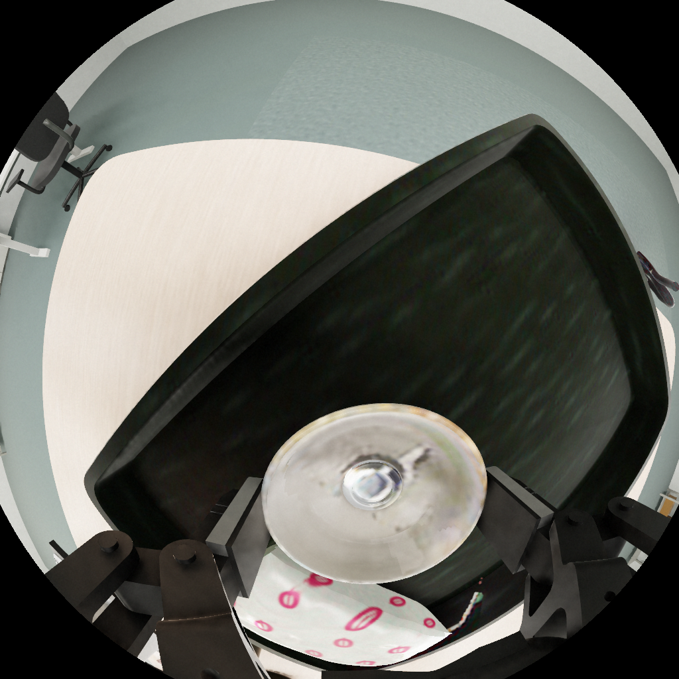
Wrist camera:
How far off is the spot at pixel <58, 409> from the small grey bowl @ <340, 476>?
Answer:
26.2 centimeters
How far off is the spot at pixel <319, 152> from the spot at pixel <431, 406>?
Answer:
16.1 centimeters
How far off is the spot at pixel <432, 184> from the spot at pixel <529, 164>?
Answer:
11.3 centimeters
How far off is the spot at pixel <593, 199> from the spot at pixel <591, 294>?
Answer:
6.8 centimeters
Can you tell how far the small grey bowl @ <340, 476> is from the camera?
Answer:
9.0 centimeters
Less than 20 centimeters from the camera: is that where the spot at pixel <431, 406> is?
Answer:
Yep
